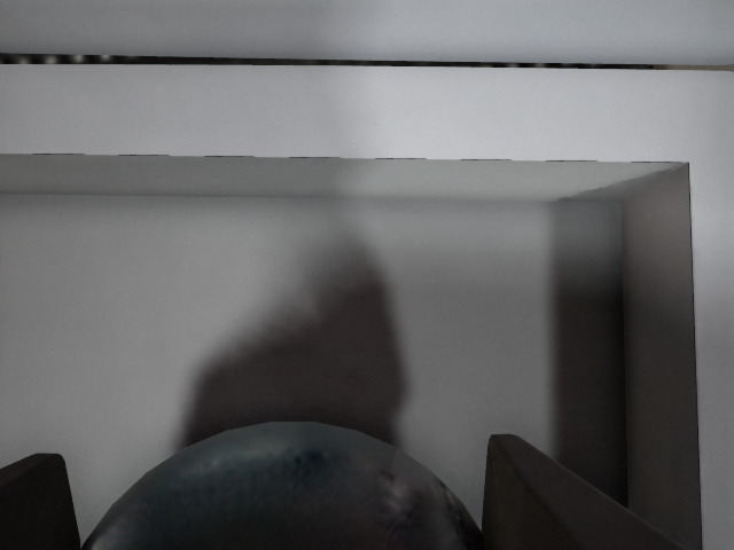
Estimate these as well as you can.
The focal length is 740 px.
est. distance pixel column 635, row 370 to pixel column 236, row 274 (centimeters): 5.6
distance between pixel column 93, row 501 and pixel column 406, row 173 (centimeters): 6.1
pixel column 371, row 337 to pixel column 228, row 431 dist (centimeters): 2.8
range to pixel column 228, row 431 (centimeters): 8.0
